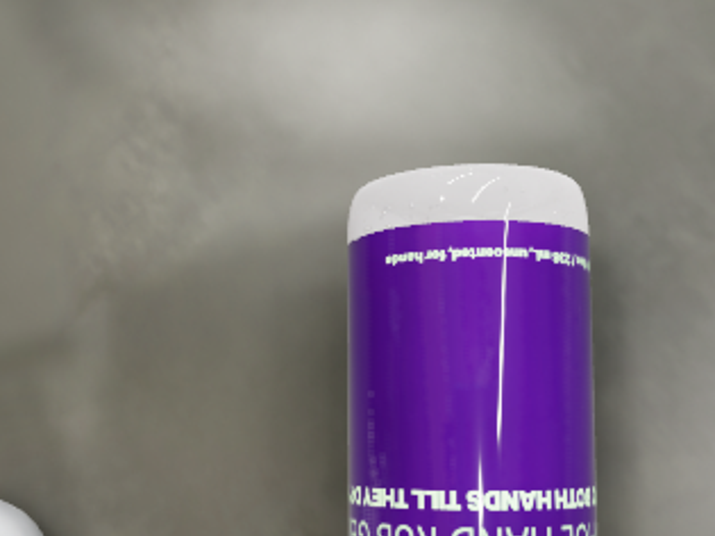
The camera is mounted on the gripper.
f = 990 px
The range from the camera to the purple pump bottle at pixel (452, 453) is 17.3cm.
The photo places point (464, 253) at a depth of 17.9cm.
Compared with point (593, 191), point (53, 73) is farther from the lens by 3.9cm.
